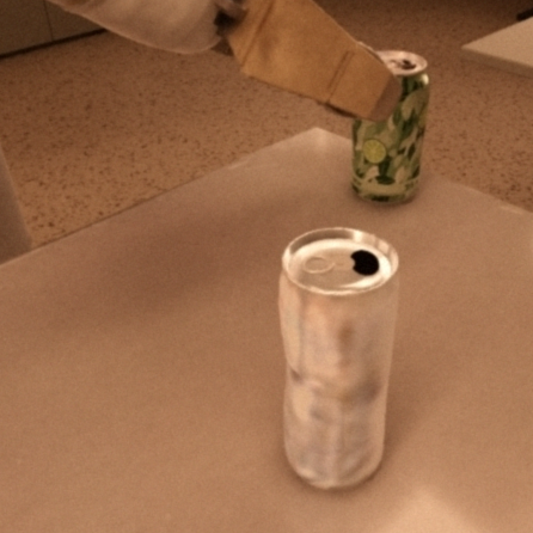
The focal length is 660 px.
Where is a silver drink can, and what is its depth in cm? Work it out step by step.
Pixel: (328, 354)
Edge pixels: (286, 359), (391, 359)
Span in pixels = 391 − 286 = 105 px
Actual span ≈ 4.9 cm
Depth = focal length × actual span / span in pixels = 660 × 4.9 / 105 = 30.8 cm
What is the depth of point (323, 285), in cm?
28.0
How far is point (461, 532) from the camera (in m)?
0.331
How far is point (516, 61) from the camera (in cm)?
122.7
